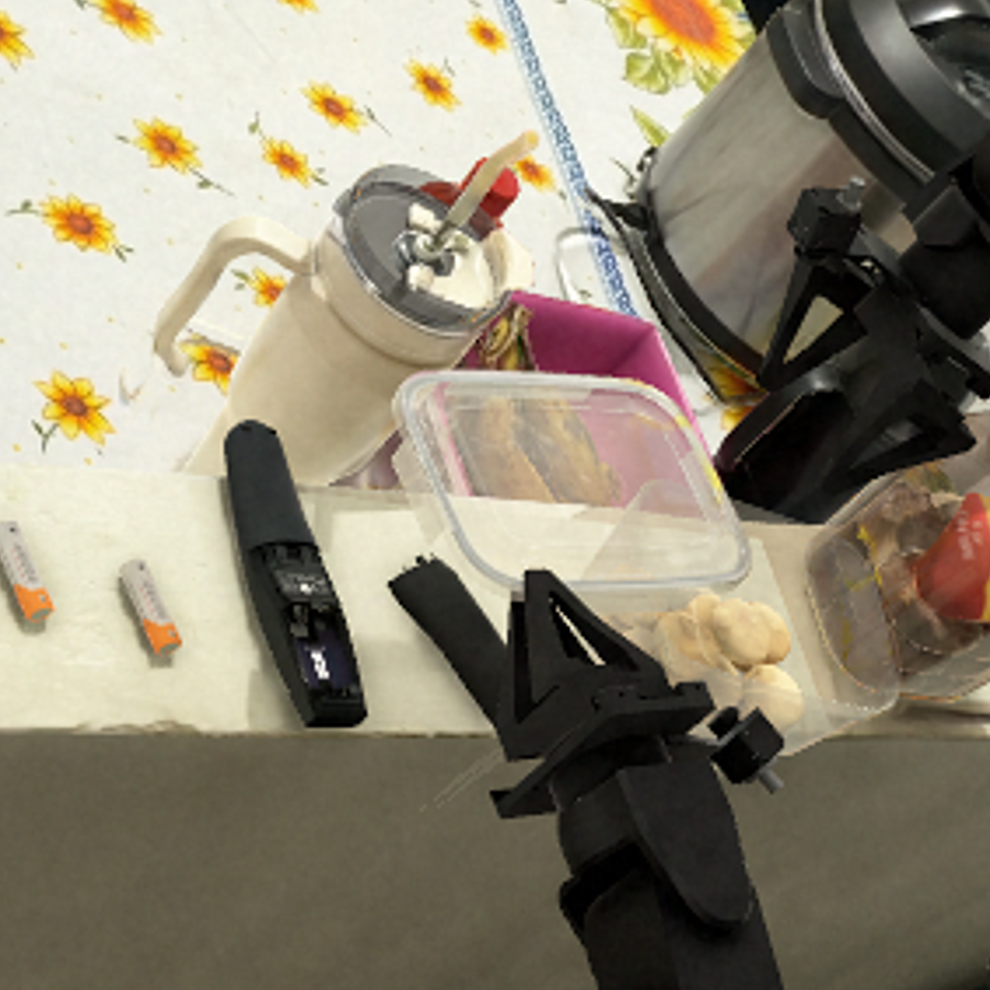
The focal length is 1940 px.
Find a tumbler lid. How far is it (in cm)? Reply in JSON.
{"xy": [484, 278], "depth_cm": 108.7}
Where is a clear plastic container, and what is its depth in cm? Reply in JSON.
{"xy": [484, 481], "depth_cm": 93.9}
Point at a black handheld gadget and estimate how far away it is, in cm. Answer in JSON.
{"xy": [257, 470], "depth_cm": 103.5}
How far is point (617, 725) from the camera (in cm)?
85.2
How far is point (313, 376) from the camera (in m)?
1.093
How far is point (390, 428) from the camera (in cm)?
113.8
